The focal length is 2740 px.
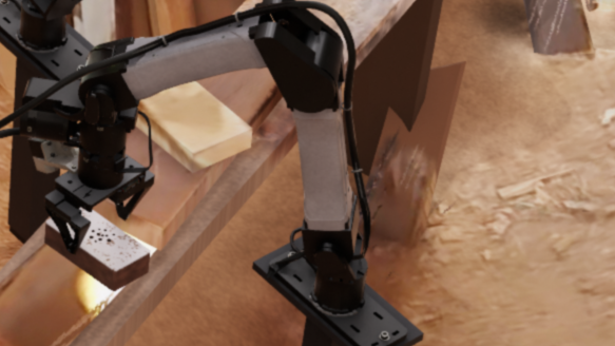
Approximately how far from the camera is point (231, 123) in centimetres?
361.5

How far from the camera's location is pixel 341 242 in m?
3.374

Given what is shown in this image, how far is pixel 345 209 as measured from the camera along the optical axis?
3.350m

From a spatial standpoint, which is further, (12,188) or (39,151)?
(12,188)

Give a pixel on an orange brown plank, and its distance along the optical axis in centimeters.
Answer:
(27,298), 341.7 centimeters

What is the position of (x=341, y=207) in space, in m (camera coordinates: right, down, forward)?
(0.041, 0.042, 3.344)

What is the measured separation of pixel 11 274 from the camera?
344.3 cm

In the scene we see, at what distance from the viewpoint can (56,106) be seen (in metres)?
3.304

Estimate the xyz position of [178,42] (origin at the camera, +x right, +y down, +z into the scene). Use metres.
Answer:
(-0.152, -0.153, 3.230)

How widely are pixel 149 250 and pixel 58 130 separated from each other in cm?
22.6

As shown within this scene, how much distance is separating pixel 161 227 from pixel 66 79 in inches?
13.65

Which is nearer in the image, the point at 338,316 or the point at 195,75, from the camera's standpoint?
the point at 195,75

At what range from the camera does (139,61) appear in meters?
3.237

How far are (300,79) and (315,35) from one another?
0.067m

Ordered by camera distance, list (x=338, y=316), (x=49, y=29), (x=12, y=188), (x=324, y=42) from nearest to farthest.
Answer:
(x=324, y=42)
(x=338, y=316)
(x=49, y=29)
(x=12, y=188)

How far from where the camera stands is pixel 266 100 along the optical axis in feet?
12.173

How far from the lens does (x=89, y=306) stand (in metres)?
3.418

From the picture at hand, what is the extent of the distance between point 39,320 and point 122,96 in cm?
32.2
